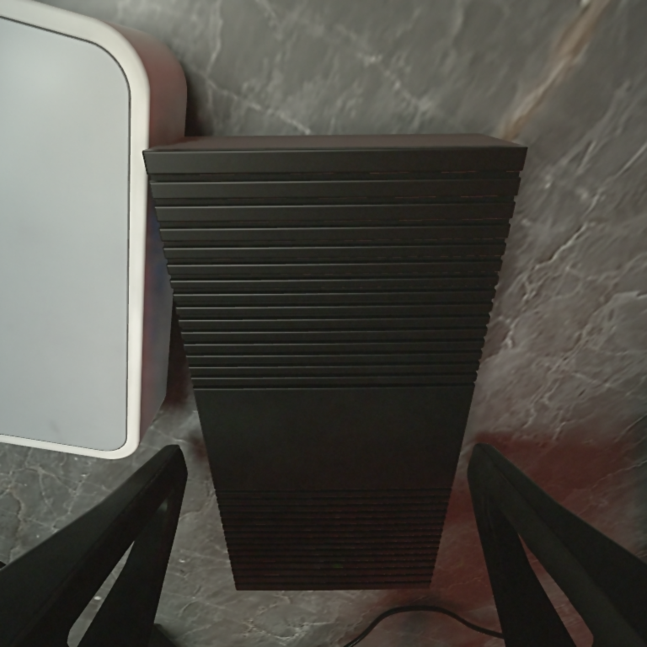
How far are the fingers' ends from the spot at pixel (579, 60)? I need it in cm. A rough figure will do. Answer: Looks like 12 cm.
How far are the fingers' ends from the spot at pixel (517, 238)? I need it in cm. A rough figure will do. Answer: Looks like 9 cm.
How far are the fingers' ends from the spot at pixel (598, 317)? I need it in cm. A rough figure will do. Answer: Looks like 9 cm.
